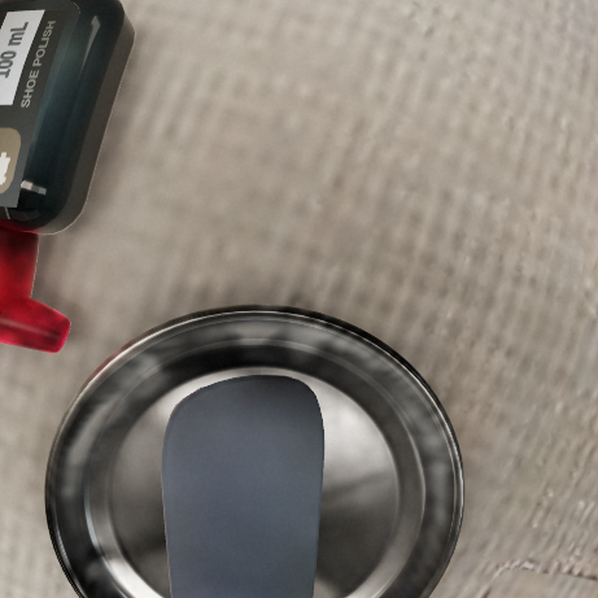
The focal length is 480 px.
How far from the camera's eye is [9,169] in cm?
10.9

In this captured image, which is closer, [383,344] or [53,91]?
[53,91]

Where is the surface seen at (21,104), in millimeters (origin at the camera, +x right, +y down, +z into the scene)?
(-73, -57, 109)

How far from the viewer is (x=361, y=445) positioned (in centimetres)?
15.4

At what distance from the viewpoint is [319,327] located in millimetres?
138

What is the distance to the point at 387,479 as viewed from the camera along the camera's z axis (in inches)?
6.10

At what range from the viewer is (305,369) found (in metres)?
0.151

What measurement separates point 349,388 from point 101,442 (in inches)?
3.29

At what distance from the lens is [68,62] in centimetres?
11.1

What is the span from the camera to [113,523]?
145mm

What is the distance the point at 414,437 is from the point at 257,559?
71mm

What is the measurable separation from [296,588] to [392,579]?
0.222ft

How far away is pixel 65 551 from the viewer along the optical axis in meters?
0.131

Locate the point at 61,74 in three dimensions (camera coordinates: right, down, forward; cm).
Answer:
(-6.2, -6.4, 11.1)

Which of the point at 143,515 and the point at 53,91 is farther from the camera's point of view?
the point at 143,515

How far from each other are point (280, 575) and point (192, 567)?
0.073ft

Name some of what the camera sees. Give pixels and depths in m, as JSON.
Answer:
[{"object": "dark green bottle", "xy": [11, 118], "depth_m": 0.109}]
